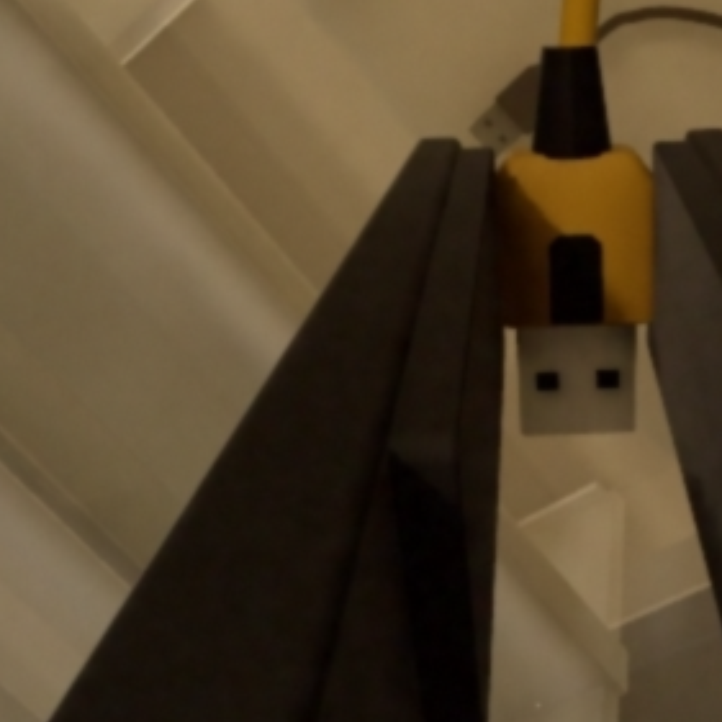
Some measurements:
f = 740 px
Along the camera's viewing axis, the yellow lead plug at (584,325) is 0.070 meters out.
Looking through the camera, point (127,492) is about 0.131 meters away.
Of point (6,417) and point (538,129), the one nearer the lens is point (538,129).
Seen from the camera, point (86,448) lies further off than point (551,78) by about 0.068 meters.
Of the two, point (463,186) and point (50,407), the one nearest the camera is point (463,186).
